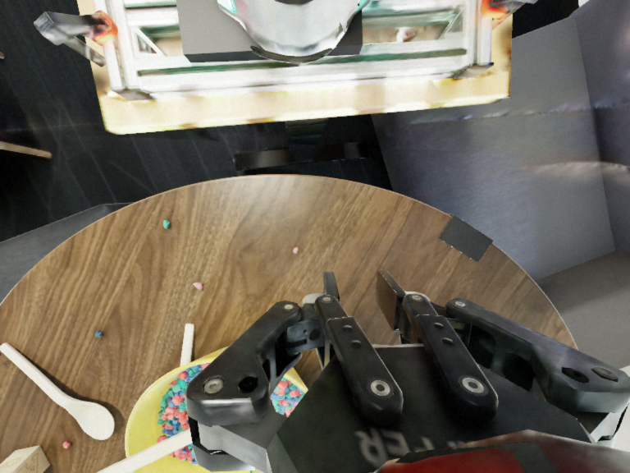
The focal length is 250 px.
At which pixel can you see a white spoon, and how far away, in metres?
(97, 427), 0.280 metres

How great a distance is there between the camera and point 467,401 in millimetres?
65

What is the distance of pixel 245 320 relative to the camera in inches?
10.63

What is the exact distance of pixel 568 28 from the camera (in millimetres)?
851

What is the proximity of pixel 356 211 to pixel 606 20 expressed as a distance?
1174 mm

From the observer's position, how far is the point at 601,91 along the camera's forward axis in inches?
32.88

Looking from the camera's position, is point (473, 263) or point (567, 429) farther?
point (473, 263)

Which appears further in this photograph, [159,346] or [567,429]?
[159,346]

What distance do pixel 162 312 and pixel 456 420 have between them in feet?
0.925

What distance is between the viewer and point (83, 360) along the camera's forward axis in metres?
0.272

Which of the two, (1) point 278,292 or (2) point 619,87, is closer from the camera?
(1) point 278,292

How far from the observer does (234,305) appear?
267mm

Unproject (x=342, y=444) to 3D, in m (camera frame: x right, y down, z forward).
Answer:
(0.006, 0.049, 0.060)

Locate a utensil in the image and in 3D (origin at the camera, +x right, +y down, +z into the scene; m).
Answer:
[156,451], at (-0.122, 0.165, 0.195)

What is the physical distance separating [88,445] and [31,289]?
191 mm

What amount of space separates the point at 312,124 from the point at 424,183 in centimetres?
55.9

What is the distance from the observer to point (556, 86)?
0.870 metres

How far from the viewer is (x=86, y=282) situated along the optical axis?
0.846 ft

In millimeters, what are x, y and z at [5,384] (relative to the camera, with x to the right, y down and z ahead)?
(-335, 160, 275)
